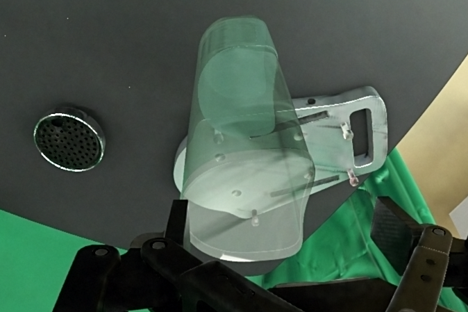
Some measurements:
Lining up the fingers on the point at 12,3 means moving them 9.8 inches to the left and 5.3 inches up.
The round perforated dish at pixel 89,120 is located 11.2 inches from the end effector's fingertips.
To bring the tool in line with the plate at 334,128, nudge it right.
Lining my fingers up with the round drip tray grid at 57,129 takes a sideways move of 8.4 inches to the left.
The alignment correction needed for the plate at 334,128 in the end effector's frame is 4.4 inches to the right and 0.5 inches down.
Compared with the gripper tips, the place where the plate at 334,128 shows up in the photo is higher.
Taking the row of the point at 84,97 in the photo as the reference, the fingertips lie below it.
